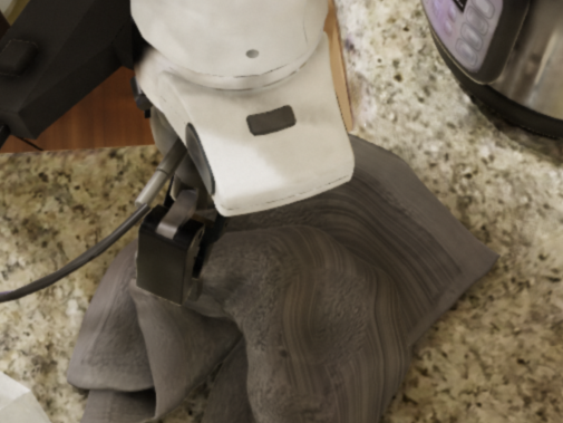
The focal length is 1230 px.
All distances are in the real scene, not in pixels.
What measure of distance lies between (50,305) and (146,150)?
0.469 ft

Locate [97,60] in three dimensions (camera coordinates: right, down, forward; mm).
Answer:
(-86, -71, 583)

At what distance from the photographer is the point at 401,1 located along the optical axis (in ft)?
3.361

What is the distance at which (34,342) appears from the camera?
2.812 feet

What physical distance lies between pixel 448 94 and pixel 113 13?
44.5cm

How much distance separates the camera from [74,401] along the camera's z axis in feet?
2.752

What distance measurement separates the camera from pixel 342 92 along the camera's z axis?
1255mm

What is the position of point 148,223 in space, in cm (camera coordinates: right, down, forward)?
(-6.5, 0.6, 61.6)

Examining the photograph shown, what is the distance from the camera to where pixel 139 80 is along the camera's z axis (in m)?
0.572

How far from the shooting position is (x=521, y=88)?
921 millimetres

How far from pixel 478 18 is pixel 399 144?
0.421 feet

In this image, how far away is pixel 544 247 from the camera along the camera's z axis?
920 mm

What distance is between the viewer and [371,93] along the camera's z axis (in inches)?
38.47

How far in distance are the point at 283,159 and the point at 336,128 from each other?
0.092 feet

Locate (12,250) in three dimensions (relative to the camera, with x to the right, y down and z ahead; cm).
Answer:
(-19.0, 2.7, 88.9)

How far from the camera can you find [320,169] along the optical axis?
0.536m
